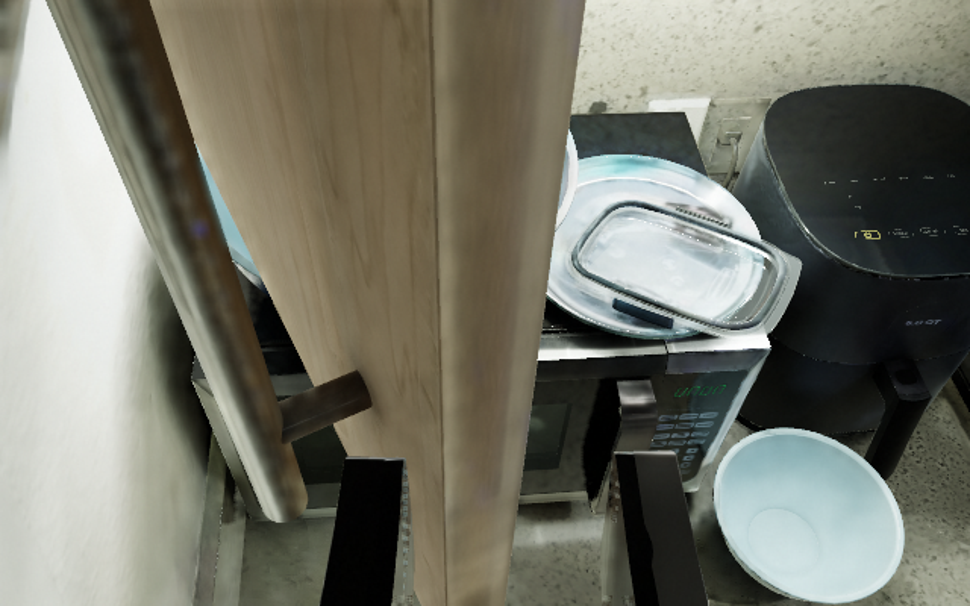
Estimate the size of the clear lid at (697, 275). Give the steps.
True span: about 18.6 cm
Edge pixels: (579, 234), (786, 307)
Apparent span = sqrt((786 - 579)^2 + (307 - 234)^2) = 219 px
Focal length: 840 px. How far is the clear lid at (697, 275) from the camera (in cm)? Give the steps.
Distance from the camera = focal length * true span / apparent span = 840 * 18.6 / 219 = 71.3 cm
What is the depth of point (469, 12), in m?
0.083
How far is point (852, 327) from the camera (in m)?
0.814
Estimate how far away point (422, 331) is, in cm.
13.0
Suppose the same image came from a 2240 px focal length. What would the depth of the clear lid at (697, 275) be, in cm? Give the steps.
Distance from the camera = focal length * true span / apparent span = 2240 * 18.6 / 219 = 190.2 cm
